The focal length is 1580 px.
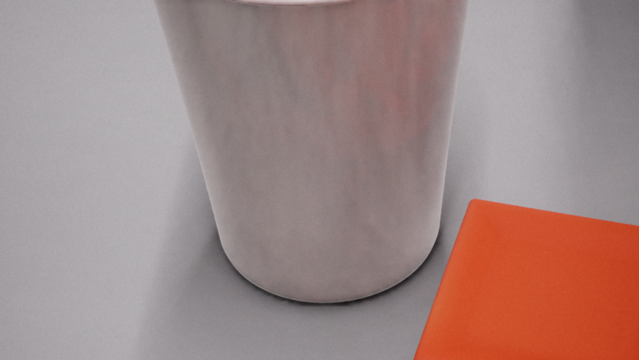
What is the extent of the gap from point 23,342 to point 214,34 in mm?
112

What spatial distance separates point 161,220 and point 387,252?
0.07 metres

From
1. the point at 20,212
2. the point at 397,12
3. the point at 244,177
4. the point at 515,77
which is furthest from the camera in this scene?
the point at 515,77

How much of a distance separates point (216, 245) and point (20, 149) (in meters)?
0.08

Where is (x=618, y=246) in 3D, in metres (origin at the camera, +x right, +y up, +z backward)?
(0.068, -0.015, -0.359)

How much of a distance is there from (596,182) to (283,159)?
0.376ft

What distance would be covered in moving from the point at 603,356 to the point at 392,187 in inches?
3.25

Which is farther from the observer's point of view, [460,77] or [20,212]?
[460,77]

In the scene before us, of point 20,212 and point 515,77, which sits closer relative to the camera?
point 20,212

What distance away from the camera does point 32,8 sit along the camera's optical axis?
0.54 metres

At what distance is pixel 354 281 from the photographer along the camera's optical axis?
0.42 metres

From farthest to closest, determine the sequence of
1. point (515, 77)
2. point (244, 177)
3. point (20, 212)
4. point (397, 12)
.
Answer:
point (515, 77) > point (20, 212) > point (244, 177) > point (397, 12)

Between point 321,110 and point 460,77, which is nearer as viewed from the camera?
point 321,110

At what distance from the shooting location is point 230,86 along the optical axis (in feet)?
1.22

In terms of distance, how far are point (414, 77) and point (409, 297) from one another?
7.6 cm

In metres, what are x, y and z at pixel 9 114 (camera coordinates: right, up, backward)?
(-0.097, 0.020, -0.494)

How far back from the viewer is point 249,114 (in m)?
0.38

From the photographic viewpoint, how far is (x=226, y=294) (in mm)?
431

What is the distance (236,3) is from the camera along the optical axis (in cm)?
34.8

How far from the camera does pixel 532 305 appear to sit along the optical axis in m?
0.35

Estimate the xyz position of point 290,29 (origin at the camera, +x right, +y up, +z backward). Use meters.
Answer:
(-0.006, 0.033, -0.350)

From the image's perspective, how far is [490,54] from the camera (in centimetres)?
50.4

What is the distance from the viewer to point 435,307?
0.35m
